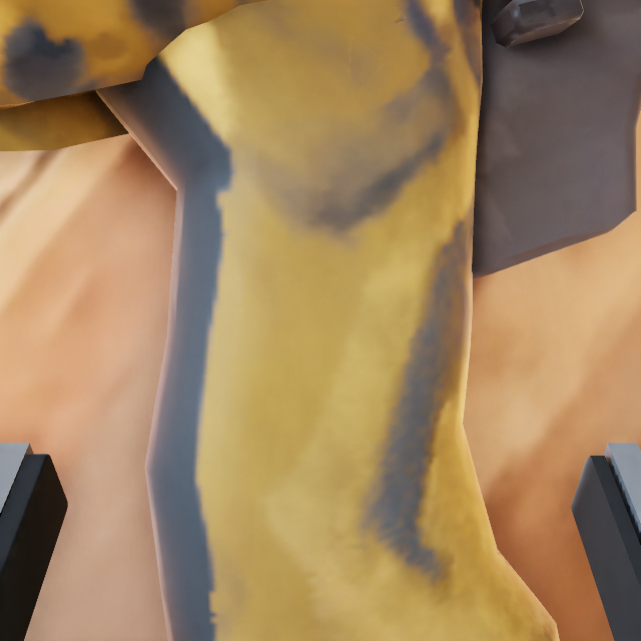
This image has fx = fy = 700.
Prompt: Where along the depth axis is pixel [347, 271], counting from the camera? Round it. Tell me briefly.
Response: Looks like 9 cm.

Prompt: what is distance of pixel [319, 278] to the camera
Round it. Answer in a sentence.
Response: Its depth is about 8 cm.

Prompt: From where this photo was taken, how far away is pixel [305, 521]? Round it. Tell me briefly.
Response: 8 cm or so.

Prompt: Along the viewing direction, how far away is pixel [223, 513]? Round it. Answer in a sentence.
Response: The camera is 8 cm from pixel [223, 513].

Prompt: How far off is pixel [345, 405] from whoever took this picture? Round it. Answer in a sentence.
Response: It's about 8 cm away.

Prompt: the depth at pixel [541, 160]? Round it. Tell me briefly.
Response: Roughly 10 cm from the viewpoint.

